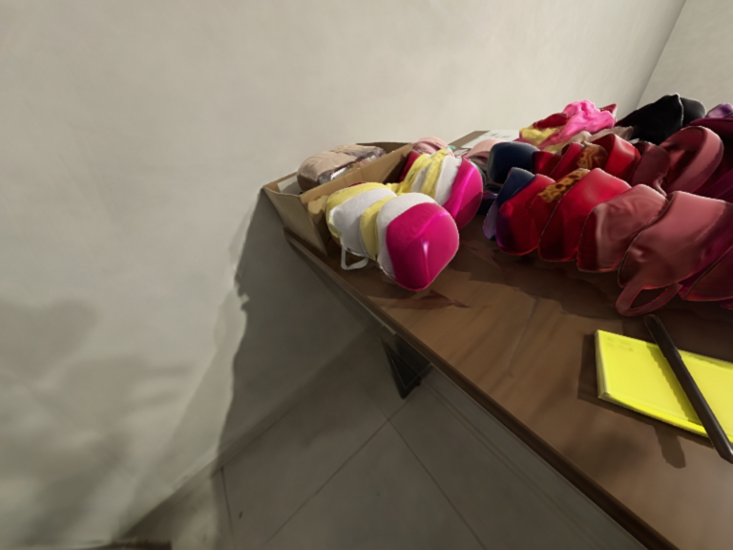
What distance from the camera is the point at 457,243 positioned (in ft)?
1.120

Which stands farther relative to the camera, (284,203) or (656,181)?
(284,203)

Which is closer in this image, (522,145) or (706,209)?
(706,209)

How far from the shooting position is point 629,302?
254 millimetres

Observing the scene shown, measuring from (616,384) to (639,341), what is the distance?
66mm

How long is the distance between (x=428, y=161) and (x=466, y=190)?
102 mm

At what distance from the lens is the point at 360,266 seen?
1.352ft

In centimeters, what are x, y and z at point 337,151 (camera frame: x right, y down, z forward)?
(-6.7, -28.5, 52.4)

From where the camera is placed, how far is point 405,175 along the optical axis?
1.519 ft

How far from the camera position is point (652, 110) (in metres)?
0.402

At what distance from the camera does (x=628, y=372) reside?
0.211m

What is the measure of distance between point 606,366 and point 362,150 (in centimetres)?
54.9

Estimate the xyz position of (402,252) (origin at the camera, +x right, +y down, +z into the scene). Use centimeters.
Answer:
(5.0, -3.1, 31.5)

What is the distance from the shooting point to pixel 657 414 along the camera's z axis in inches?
7.44

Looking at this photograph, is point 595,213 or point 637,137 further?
point 637,137

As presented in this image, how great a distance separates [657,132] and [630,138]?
3.5cm

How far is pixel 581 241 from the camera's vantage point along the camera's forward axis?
272 millimetres
